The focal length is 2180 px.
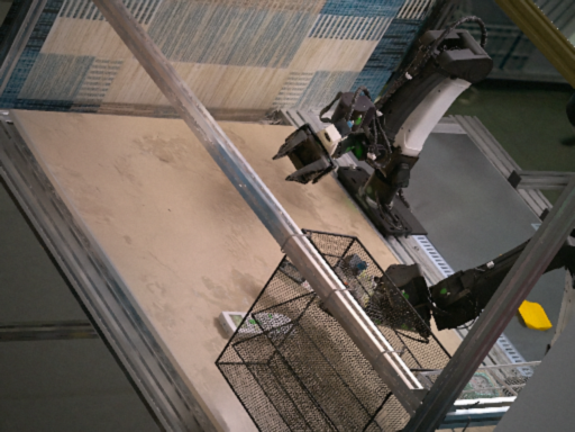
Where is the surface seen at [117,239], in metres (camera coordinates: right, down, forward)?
(-0.301, 0.041, 3.855)

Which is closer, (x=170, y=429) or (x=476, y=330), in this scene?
(x=476, y=330)

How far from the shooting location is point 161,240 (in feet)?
12.855

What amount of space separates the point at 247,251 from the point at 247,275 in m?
0.076

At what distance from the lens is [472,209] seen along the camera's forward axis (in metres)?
4.566

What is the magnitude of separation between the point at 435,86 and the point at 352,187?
0.315 meters

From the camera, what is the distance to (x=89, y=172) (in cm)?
398.3

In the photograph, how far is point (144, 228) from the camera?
3921 millimetres

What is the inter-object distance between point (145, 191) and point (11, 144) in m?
0.260

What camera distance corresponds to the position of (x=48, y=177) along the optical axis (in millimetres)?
3927

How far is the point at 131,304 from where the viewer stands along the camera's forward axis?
3740mm

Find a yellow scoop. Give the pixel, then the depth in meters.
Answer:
(532, 320), 4.317 meters

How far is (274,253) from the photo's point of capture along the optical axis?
13.326 ft

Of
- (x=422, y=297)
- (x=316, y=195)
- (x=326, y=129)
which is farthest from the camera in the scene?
(x=316, y=195)

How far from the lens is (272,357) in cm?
344.8

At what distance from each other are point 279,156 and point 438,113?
0.370 meters

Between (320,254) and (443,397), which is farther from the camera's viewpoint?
(320,254)

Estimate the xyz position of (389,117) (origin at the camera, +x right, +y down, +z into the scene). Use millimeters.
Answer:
(195, -188, 4175)
